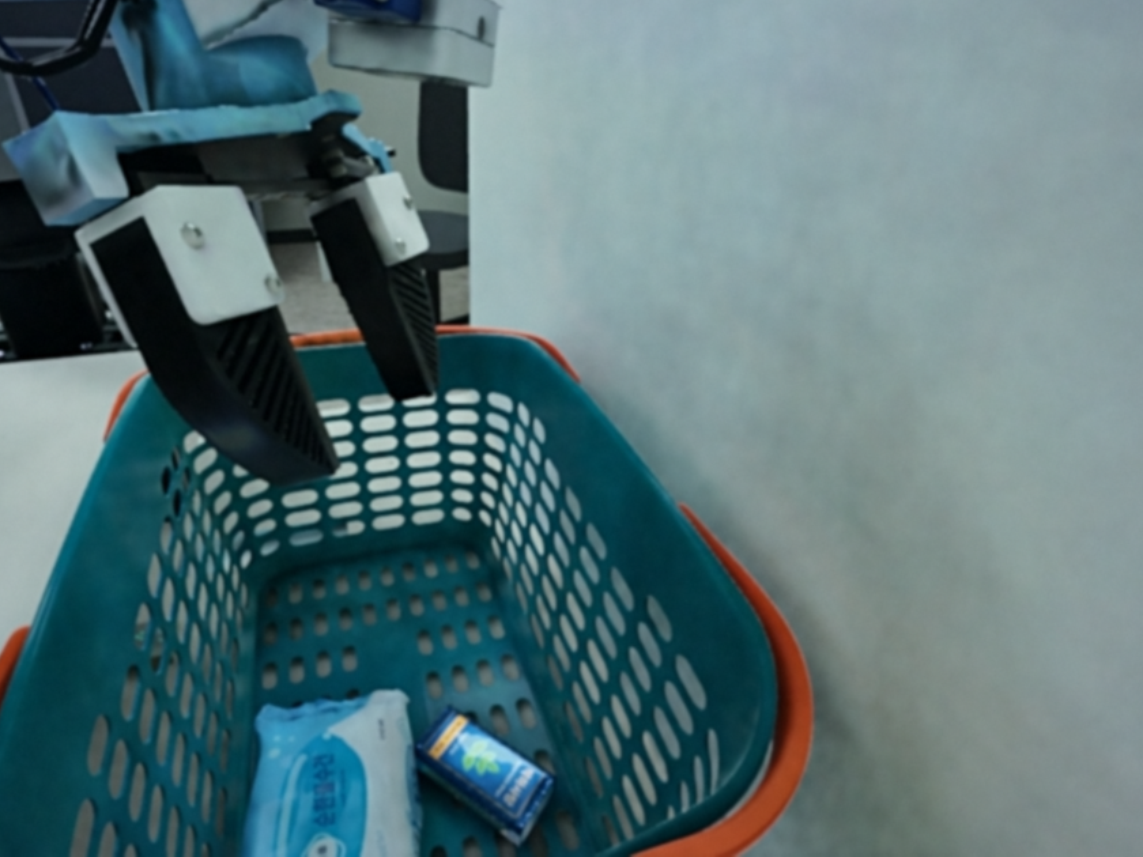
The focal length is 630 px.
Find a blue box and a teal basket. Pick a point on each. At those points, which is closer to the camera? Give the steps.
Blue box: pixel (506, 774), depth ~ 35.8 cm
Teal basket: pixel (68, 674), depth ~ 22.5 cm
Comparison: 22.5 < 35.8
Answer: teal basket
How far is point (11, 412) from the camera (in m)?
0.461
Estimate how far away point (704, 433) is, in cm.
29.7
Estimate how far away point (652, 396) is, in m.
0.340
